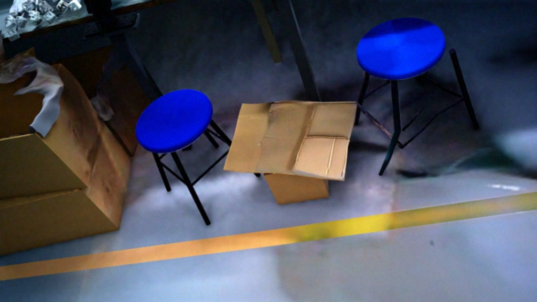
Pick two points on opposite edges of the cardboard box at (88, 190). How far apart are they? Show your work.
Actual size ~ 64.2 cm
Edges: (11, 253), (131, 157)
Size in pixels = sqrt((131 - 11)**2 + (253 - 157)**2) = 154 px
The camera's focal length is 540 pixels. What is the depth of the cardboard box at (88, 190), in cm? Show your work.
Distance from the camera = focal length * actual size / size in pixels = 540 * 64.2 / 154 = 225.1 cm
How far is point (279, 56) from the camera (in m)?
2.60
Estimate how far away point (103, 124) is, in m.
2.29
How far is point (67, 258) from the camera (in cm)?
223.3
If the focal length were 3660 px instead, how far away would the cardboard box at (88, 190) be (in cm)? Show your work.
Distance from the camera = focal length * actual size / size in pixels = 3660 * 64.2 / 154 = 1525.8 cm
